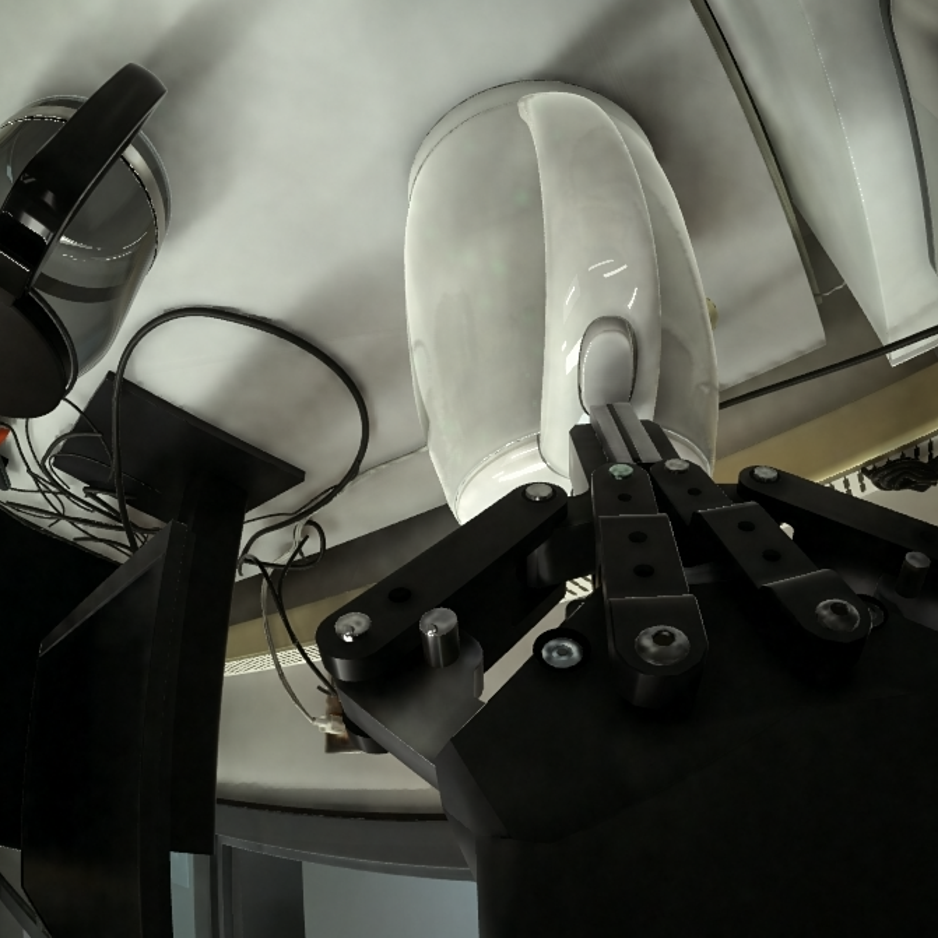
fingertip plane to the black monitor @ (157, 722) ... 2.6 centimetres.
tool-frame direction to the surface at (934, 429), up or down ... Down.
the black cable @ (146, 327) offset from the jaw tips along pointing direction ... 28.1 centimetres.
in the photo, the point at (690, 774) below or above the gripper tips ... Below.
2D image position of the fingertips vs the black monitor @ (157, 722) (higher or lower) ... Higher.
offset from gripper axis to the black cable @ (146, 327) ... Left by 31.0 centimetres, down by 3.2 centimetres.
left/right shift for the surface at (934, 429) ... Right by 30.0 centimetres.
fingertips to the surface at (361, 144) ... Left by 10.7 centimetres, up by 9.0 centimetres, forward by 22.5 centimetres.
